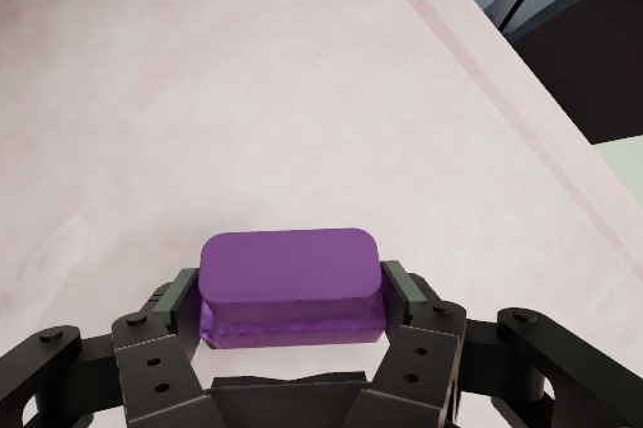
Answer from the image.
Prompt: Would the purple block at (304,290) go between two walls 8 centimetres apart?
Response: yes

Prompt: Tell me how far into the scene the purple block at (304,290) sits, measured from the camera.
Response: Its depth is about 12.5 centimetres.

